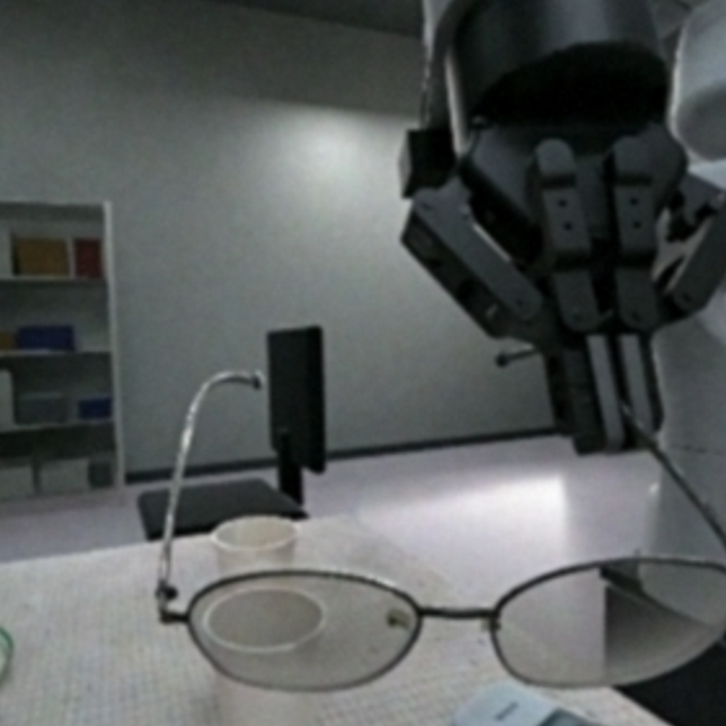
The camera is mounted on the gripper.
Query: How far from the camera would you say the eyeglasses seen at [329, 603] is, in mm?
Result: 111 mm.
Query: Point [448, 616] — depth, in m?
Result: 0.115 m.
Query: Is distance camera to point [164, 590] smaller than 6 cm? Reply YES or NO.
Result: NO.
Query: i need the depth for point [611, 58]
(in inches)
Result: 7.8 in.
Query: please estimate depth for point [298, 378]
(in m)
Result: 1.512 m.
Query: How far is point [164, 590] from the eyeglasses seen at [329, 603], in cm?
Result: 4.1 cm.
